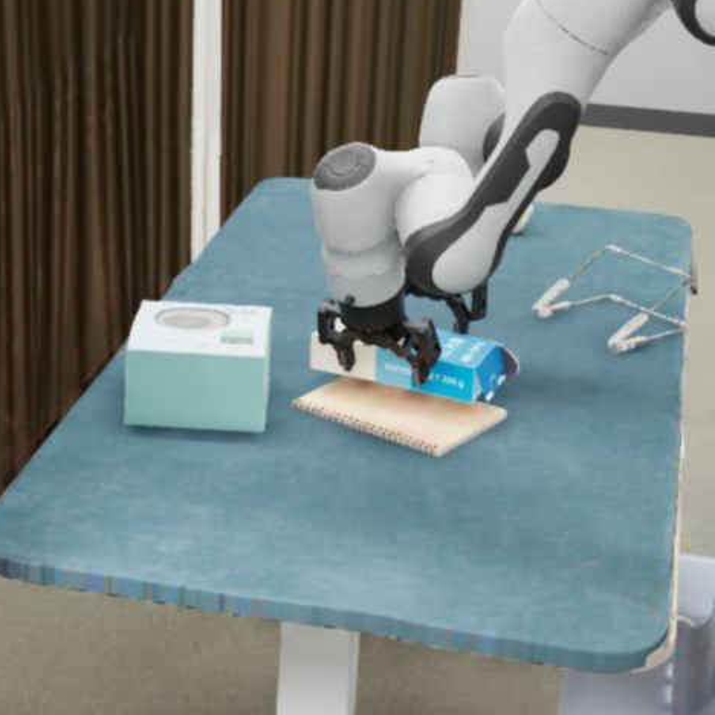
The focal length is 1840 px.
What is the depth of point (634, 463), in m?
2.11
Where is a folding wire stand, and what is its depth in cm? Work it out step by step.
Position in the image: (613, 344)
Opposite edges: (560, 279), (688, 326)
Size in the image = sqrt((688 - 560)**2 + (326 - 279)**2) = 136 px
True size ~ 18.5 cm
Distance from the camera = focal length * true size / size in the image = 1840 * 18.5 / 136 = 250.3 cm
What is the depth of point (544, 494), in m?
2.03
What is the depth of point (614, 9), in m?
1.80
